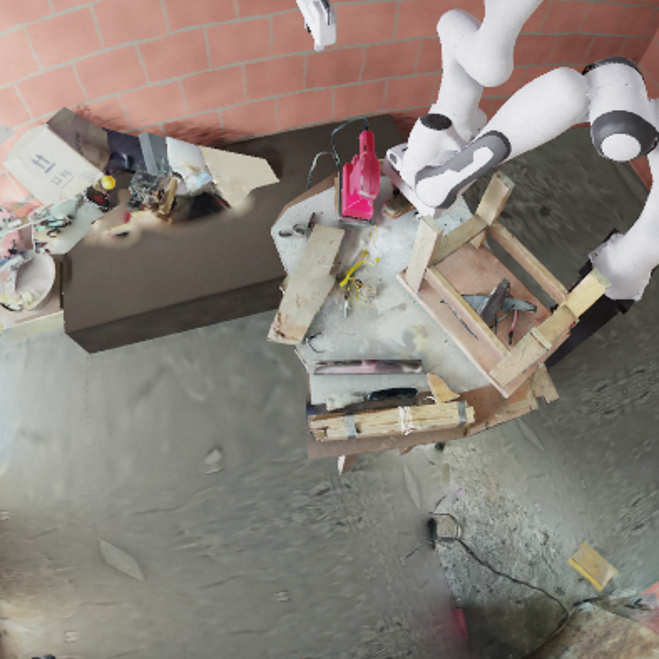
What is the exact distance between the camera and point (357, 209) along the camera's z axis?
3.773ft

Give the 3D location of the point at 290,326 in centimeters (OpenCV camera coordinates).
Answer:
(-8.7, -0.5, 108.3)

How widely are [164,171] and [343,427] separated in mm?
1352

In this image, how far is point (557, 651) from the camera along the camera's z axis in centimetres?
141.4

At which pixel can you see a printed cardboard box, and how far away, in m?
(72, 151), 1.598 m

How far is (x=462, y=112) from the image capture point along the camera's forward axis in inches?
45.09

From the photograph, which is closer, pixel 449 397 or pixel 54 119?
pixel 449 397

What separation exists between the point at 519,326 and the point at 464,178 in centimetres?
40.0

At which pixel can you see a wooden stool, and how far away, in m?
[424, 280], 1.064 m

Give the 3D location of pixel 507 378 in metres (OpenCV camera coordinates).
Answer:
(0.375, 0.110, 0.984)

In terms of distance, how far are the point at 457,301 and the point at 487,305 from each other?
12.0 cm

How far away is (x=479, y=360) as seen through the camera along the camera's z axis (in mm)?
1051

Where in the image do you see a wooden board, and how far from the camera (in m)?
(315, 273), 1.134 m

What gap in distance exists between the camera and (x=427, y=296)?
3.633 ft

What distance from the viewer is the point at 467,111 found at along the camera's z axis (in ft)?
3.743

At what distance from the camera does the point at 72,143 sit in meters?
1.627

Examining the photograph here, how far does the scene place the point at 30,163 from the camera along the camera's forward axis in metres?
1.540

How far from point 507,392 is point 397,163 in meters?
0.589

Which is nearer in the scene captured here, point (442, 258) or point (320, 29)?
point (320, 29)

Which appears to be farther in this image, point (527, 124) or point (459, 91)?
point (459, 91)
